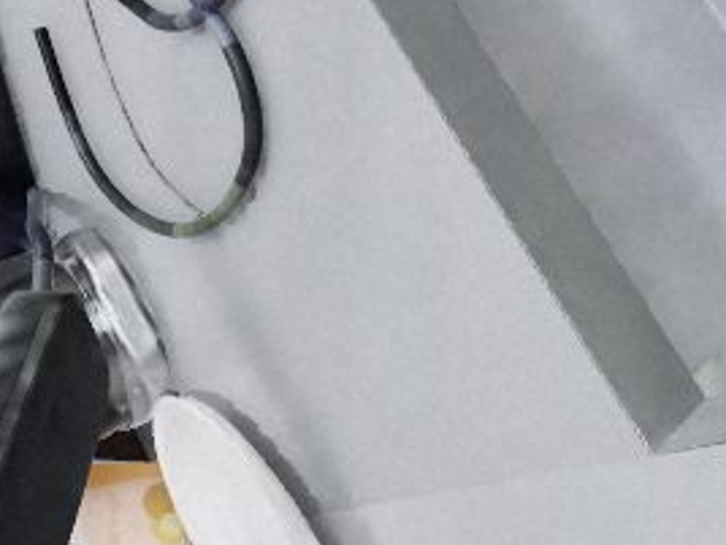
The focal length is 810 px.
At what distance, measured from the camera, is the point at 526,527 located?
341mm

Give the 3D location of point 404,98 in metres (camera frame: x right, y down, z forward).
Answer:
(0.016, -0.064, 0.285)

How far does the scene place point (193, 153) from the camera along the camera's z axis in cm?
43.9

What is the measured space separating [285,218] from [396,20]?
13.6 centimetres

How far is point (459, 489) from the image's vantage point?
36.9cm

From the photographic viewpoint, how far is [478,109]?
11.12 inches

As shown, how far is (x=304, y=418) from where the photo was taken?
1.532 ft

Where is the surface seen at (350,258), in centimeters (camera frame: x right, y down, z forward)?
(-0.5, -0.8, 35.9)

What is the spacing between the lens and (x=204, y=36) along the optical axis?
14.86 inches

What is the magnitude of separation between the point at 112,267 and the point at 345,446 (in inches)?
9.87

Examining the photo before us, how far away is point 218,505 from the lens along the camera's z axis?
65.0cm

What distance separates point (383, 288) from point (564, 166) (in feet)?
0.303

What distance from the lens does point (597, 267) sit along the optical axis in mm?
284

